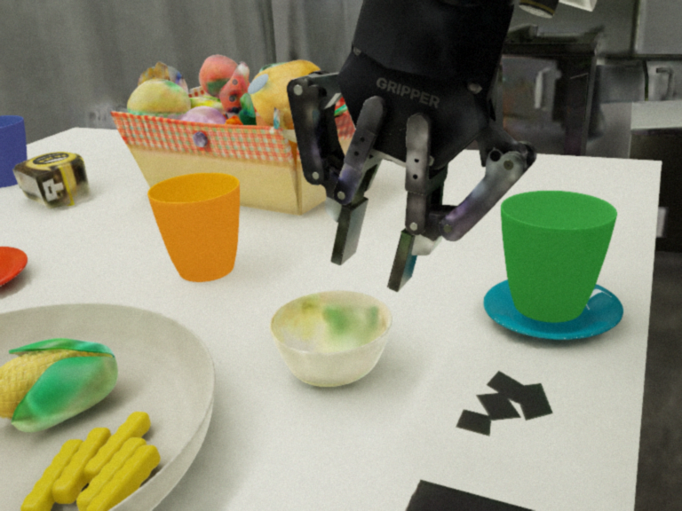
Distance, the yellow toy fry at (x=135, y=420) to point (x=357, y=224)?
Roughly 17.6 cm in a straight line.
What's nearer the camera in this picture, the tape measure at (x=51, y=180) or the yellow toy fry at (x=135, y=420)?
Closer: the yellow toy fry
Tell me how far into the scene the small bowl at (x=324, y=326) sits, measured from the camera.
The depth is 50.0 cm.
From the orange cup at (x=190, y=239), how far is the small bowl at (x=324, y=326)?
Roughly 15.5 cm.
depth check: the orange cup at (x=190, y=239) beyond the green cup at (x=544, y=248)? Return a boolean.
true
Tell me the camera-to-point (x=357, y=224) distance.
Maybe 40.8 cm.
